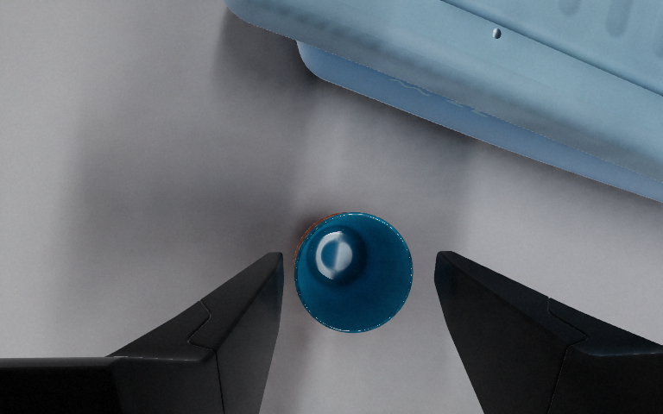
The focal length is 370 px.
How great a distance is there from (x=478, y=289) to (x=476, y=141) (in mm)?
144

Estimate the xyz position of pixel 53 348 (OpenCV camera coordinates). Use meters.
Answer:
(-0.137, 0.069, 0.181)

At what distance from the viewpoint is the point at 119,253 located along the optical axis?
185mm

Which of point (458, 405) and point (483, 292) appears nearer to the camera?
point (483, 292)

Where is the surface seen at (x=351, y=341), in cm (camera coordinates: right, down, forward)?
(1.1, 7.2, 19.7)

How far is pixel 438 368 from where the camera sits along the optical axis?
0.202 m

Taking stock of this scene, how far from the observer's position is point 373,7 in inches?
3.92

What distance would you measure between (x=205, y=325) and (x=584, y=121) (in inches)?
4.51

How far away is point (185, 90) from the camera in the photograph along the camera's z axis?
19.0cm

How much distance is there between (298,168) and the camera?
0.195 m

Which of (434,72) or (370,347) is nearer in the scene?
(434,72)

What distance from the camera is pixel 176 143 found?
0.620 ft

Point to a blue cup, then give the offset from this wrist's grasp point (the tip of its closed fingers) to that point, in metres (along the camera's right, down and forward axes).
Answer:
(336,254), offset (-0.006, 0.004, 0.065)

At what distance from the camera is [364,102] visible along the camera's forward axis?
0.200 metres

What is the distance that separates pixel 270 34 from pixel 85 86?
97mm

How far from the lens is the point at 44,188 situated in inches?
7.17

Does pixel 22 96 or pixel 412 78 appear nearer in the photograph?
pixel 412 78

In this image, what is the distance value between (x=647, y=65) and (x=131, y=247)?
21.6 centimetres
